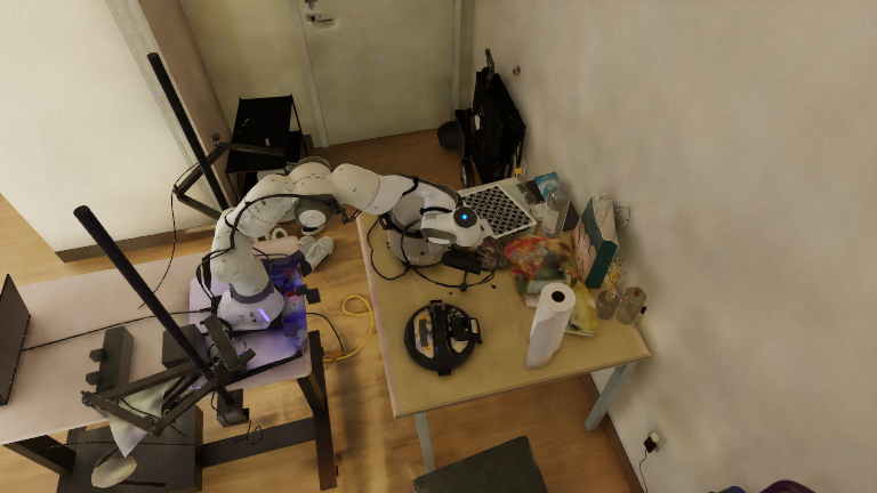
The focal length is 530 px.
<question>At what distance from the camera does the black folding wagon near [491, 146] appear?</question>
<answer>Approximately 2.87 metres.</answer>
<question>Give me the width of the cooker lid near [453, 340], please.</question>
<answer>Approximately 0.25 metres.</answer>
